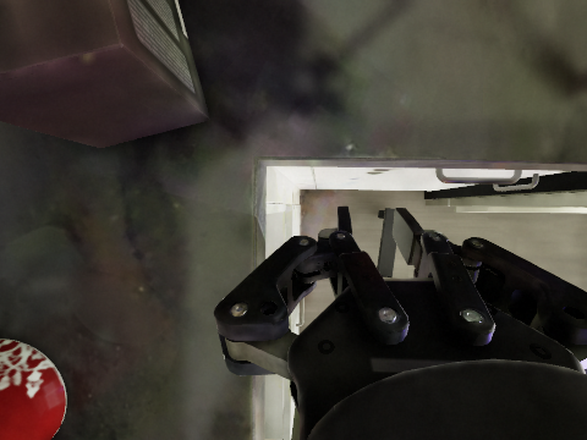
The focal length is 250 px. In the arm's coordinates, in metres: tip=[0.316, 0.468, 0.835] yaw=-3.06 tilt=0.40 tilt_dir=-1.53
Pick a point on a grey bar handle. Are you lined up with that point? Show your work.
Grey bar handle: pixel (449, 180)
Where the gripper would land: (327, 208)
Error right in the image ≈ 0.127 m
Error up in the image ≈ 0.043 m
Image right, in the arm's axes = (cos(yaw), sin(yaw)) = (cos(-3.06), sin(-3.06)) = (-0.997, -0.082)
Image up, in the arm's axes = (-sin(yaw), cos(yaw)) = (0.082, -0.997)
Move = error right × image right + error up × image up = 0.127 × (-0.997, -0.082) + 0.043 × (0.082, -0.997) = (-0.123, -0.053) m
Target = tip + move = (0.316, 0.468) + (-0.123, -0.053) = (0.193, 0.415) m
Length of the move = √((-0.123)² + (-0.053)²) = 0.134 m
Lined up (within 0.02 m)? 0.134 ≥ 0.02, so no
